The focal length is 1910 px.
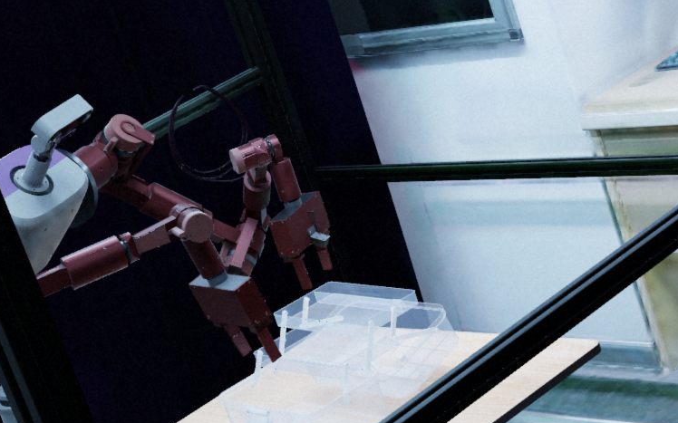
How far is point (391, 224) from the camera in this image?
5052 millimetres

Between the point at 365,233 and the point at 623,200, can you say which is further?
the point at 365,233

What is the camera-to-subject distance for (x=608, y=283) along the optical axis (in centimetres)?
268.5

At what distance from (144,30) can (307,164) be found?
23.65 inches

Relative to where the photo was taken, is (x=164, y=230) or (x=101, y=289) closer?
(x=164, y=230)

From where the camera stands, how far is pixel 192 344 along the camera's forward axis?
525.7 centimetres

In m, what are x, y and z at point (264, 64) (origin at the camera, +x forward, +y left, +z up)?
(4.888, 0.191, 0.376)

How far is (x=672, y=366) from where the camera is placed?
4.86m

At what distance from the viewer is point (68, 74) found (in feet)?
16.40

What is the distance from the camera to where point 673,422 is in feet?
15.03

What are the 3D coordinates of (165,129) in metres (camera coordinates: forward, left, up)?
(4.700, 0.427, 0.201)

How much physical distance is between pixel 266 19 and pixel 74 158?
45.30 inches

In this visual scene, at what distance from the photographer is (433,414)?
8.054 ft

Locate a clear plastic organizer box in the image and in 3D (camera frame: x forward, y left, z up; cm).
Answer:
(385, 349), at (355.8, -8.7, -25.7)

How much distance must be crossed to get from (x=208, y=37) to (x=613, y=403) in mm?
1438

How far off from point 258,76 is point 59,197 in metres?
1.20

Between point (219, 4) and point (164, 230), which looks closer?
point (164, 230)

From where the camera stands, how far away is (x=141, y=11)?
5.16m
